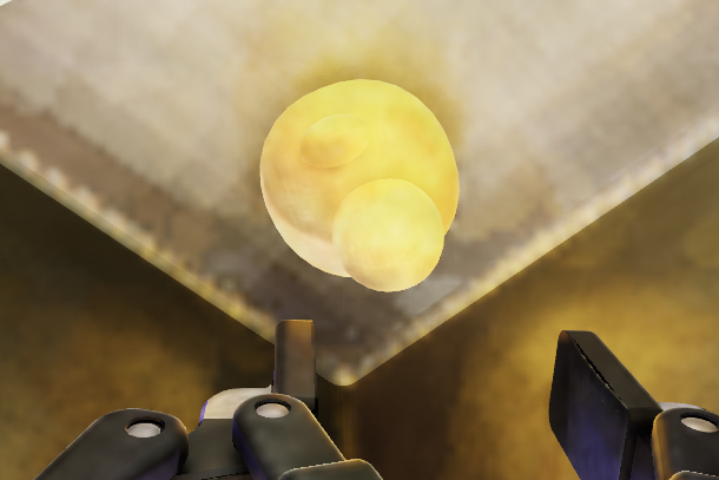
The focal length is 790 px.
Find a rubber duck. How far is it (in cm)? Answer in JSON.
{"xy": [373, 194], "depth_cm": 23.8}
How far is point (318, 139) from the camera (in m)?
0.23
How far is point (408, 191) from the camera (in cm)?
23.9
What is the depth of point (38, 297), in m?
0.26
